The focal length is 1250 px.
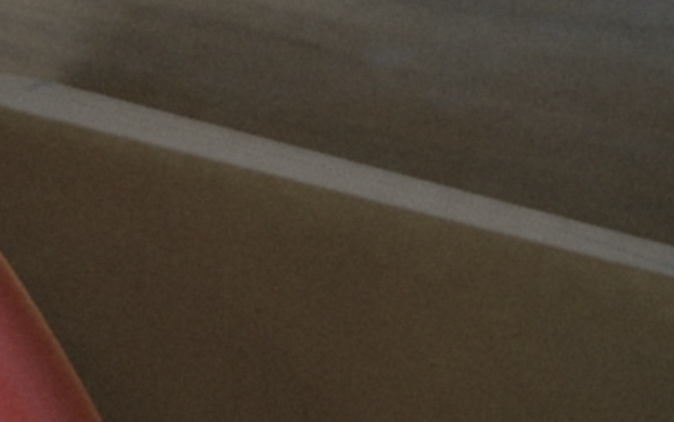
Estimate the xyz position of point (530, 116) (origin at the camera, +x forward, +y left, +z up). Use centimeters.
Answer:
(19.3, -3.0, 1.5)

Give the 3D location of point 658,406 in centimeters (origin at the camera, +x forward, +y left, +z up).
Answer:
(9.6, -2.4, -1.5)

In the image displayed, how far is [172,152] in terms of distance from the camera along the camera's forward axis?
0.12m

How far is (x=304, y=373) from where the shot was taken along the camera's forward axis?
11.0 centimetres

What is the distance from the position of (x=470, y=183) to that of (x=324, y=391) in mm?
93

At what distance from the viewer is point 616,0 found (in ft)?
0.62

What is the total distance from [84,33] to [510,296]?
0.15m

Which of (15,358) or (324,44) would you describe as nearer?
(15,358)

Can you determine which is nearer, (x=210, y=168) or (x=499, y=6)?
(x=210, y=168)

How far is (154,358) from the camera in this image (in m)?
0.12

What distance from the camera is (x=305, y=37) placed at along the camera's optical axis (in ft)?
0.70

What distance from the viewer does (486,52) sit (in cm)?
19.7

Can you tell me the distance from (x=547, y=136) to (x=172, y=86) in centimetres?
7.1

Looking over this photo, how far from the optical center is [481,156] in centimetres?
19.7

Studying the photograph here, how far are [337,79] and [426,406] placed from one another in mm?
111

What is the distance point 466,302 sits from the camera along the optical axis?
10.4 cm

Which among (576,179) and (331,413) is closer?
(331,413)

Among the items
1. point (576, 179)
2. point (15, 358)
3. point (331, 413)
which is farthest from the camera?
point (576, 179)

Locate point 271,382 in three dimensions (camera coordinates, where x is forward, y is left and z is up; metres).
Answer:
(0.112, 0.006, -0.015)

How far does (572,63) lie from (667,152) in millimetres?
20

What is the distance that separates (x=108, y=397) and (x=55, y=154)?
0.082 feet

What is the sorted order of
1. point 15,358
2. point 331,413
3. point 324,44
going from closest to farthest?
point 15,358 → point 331,413 → point 324,44

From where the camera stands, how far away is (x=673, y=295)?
0.316 ft
